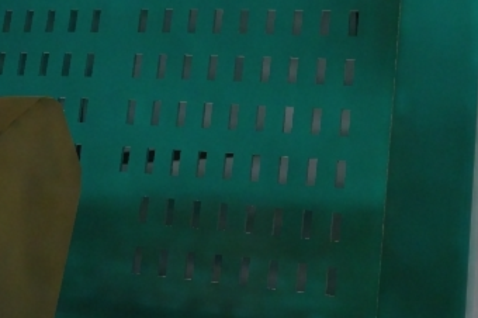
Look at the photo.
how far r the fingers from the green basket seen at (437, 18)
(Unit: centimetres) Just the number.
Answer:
3.1
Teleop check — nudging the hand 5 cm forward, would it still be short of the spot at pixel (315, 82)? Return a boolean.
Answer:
True
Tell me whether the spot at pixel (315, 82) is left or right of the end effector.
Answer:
left
